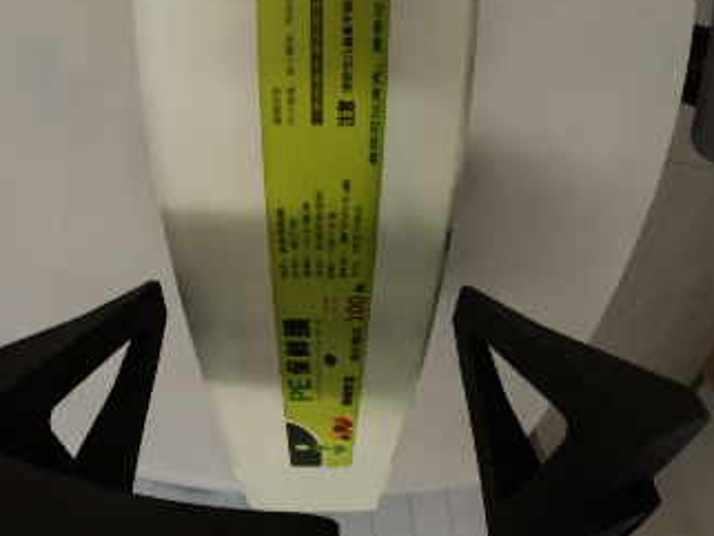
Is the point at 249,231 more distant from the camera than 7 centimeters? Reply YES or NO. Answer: YES
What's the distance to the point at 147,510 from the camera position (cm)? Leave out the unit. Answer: 3.5
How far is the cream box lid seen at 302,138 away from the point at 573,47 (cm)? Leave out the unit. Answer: 15.9
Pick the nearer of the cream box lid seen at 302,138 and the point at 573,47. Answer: cream box lid seen at 302,138
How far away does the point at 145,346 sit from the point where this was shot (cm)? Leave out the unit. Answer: 10.0
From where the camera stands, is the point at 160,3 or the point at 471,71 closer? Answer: point at 160,3
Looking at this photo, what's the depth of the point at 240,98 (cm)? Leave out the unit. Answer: 8.0
